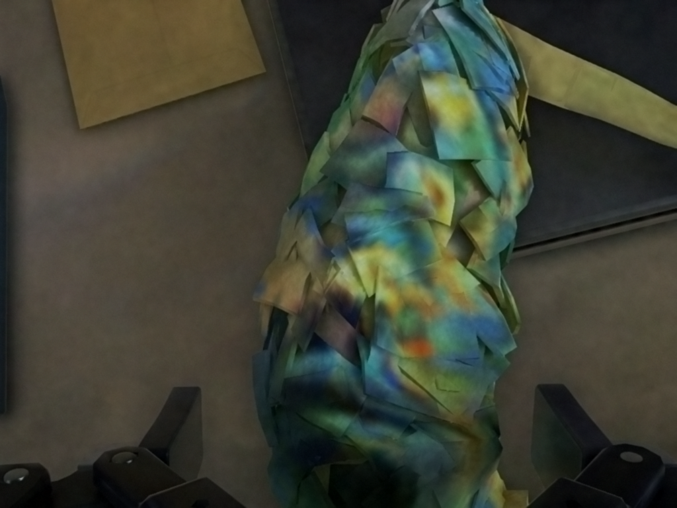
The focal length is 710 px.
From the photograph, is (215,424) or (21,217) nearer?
(215,424)

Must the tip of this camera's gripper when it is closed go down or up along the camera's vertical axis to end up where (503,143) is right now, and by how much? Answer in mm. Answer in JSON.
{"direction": "up", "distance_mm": 74}

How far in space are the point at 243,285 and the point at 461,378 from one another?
0.327 feet

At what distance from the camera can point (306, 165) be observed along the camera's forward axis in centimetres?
27.5

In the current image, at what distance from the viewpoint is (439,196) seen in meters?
0.194

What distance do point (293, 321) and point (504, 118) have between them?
111mm

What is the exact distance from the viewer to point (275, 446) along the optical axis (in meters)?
0.185

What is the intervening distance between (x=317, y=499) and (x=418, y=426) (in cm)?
3.0

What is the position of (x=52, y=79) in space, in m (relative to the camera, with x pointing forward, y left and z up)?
(0.298, 0.120, 0.073)

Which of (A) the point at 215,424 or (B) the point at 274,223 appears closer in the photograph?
(A) the point at 215,424

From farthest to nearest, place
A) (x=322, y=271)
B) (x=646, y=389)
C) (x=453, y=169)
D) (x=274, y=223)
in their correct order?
(x=274, y=223) > (x=646, y=389) > (x=453, y=169) > (x=322, y=271)

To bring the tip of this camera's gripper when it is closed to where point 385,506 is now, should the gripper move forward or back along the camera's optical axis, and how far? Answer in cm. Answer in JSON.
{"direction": "back", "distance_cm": 2.6}

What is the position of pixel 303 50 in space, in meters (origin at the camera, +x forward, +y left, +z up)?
(0.275, 0.013, 0.079)

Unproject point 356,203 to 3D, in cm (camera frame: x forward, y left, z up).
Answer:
(18.4, -0.5, 1.3)

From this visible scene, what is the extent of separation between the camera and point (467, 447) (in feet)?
0.575

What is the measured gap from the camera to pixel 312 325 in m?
0.186

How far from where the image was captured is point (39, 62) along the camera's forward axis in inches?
11.88

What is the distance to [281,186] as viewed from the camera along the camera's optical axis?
0.272m

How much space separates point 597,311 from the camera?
0.246 meters

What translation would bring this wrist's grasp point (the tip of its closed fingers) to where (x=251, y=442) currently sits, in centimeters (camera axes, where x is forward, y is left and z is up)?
(4.0, 3.7, -2.1)

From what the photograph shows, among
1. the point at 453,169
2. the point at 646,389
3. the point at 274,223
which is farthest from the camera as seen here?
the point at 274,223

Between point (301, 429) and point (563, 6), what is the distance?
196mm

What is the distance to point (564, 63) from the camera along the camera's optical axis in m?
0.232

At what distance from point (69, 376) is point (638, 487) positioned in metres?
0.192

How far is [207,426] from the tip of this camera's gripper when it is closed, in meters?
0.070

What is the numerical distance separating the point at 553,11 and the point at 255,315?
0.534 feet

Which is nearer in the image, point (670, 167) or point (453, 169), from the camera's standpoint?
point (453, 169)
